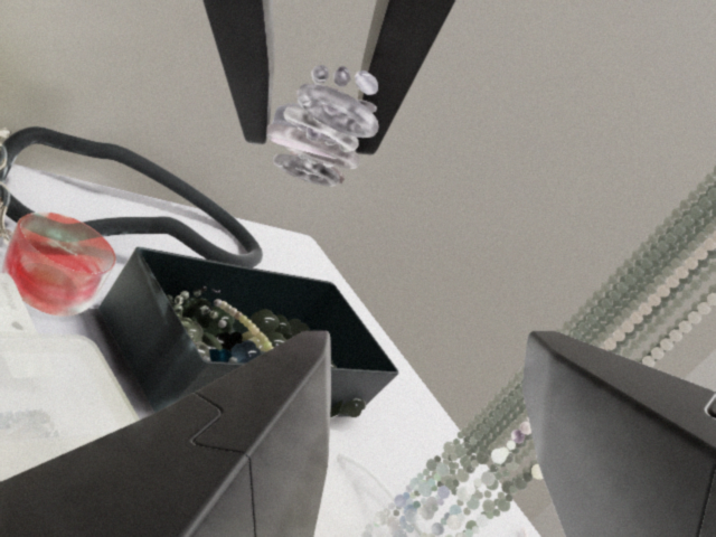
- 3D distance between the jewellery located at <323, 120> and the surface at <156, 398>: 9.8in
- measured distance the red clear cup located at <66, 274> to the surface at <105, 476>: 12.0in
- the surface at <600, 376> to the black cord necklace located at <13, 206> dist: 13.6in
- distance from camera to the red clear cup located at <66, 274>: 13.8in
- measured depth of the surface at <286, 517>: 3.4in
- farther from camera (the surface at <104, 464> vs the black cord necklace located at <13, 206>): the black cord necklace located at <13, 206>
- the surface at <156, 398> camera range: 14.0in
